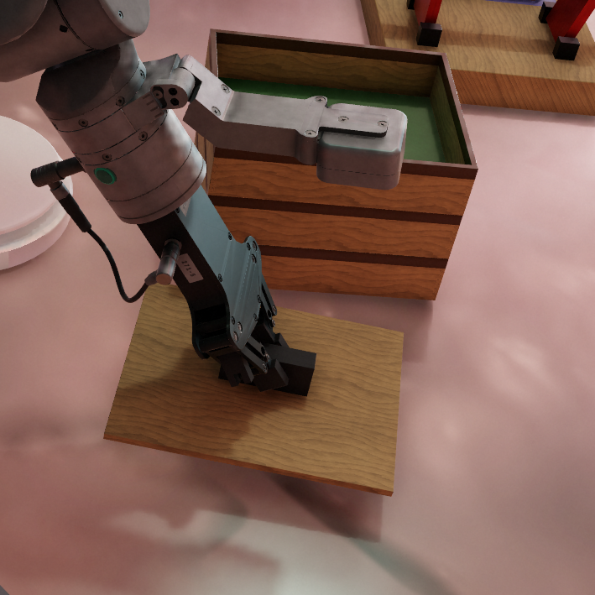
(1) Which sits further from the lens, the tray at (315,268) or pixel (294,133)?
Solution: The tray at (315,268)
(2) What's the camera's distance to pixel (430,260), in centimeters? A rough figure will do.
Solution: Approximately 90 centimetres
(3) What's the camera's distance to pixel (370,263), in centimeters? A rough figure will do.
Solution: Approximately 89 centimetres
(4) From where this photo was taken, how far away is pixel (260,326), in centimeters? A rough figure will do.
Solution: Approximately 79 centimetres
(5) If you measured straight from pixel (260,326) to the tray at (315,268) with a ruler, what would you get, in centimeters? A rough figure will do.
Solution: Approximately 12 centimetres
(6) Which one is more in the foreground, pixel (108,149) or pixel (241,191)?
Solution: Pixel (108,149)
(7) I want to know how far pixel (211,368) is from the camera. Answer in centimeters. A rough figure will do.
Solution: Approximately 80 centimetres
(8) Distance of pixel (294,133) relative to pixel (108,149), in centimeters? A rough figure will do.
Solution: Approximately 10 centimetres
